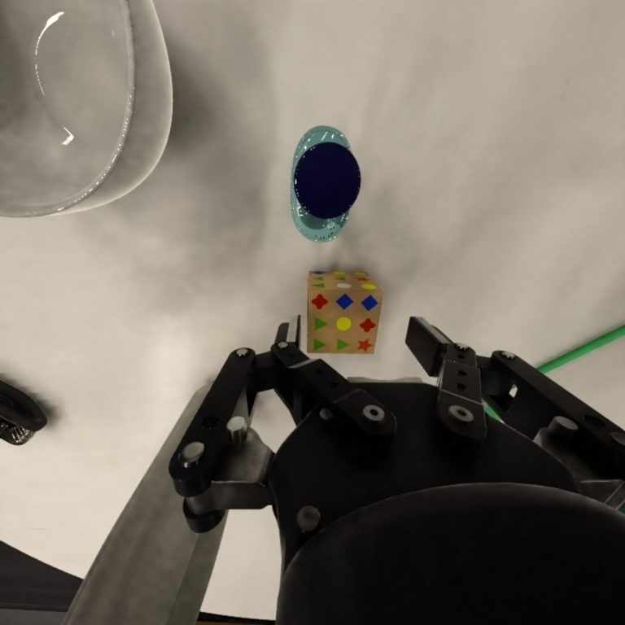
For the patterned cube at (356, 310), the width is 53 millimeters.
From where the picture was taken, the long green straw at (547, 369) is about 253 millimeters away.
The distance of the patterned cube at (356, 310) from the long green straw at (547, 369) is about 245 millimeters.
